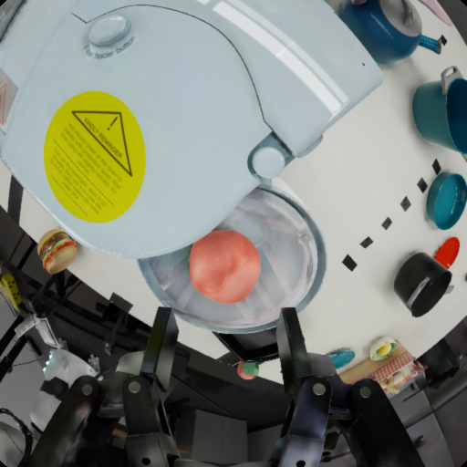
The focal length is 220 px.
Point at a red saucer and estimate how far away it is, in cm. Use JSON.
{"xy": [443, 258], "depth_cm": 35.6}
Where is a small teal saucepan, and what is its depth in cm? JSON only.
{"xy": [445, 211], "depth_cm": 30.3}
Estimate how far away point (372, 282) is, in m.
0.380
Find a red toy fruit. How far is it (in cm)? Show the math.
Position in the image: (221, 271)
Endpoints: (224, 229), (224, 303)
Size in the image = 303 - 229 = 74 px
Real size ~ 4.9 cm
Depth = focal length * real size / size in the image = 220 * 4.9 / 74 = 14.6 cm
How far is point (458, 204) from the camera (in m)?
0.288
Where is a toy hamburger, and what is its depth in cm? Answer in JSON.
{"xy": [61, 257], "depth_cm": 29.2}
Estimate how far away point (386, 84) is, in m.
0.222
